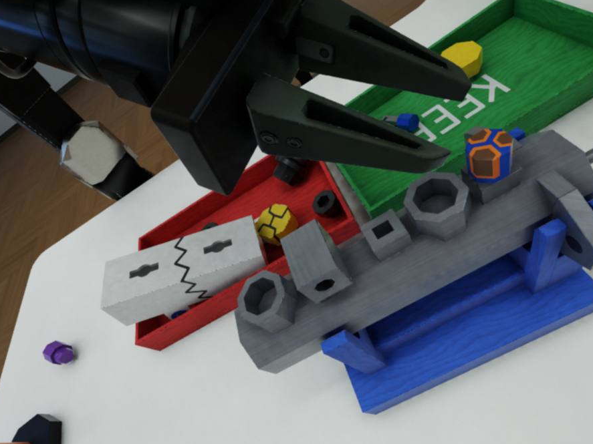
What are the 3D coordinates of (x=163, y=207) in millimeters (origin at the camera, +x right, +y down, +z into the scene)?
(-195, -20, 497)

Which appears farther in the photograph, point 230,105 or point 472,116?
point 472,116

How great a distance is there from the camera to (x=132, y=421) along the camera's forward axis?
0.327 m

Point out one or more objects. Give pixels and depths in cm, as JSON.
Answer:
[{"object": "long grey fixture", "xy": [537, 193], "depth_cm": 14.1}, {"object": "patterned stop", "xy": [497, 157], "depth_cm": 12.4}, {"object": "plug", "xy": [56, 352], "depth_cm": 40.7}]

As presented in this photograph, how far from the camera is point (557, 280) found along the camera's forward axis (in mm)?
186

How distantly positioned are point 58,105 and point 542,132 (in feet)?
1.634

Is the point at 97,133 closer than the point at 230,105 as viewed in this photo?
No

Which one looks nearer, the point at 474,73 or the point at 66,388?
the point at 474,73

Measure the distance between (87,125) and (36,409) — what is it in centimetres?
36.1

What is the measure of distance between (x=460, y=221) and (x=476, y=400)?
0.141m

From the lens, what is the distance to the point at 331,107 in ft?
0.394

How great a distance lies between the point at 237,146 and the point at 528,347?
0.721ft

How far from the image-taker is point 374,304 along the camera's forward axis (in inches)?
6.21

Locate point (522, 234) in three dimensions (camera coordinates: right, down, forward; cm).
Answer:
(10.5, 0.6, 14.8)

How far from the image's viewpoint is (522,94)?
29.7 cm

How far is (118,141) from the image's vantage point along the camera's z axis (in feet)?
1.731

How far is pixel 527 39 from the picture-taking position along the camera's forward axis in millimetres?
327

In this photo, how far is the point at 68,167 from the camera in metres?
0.478
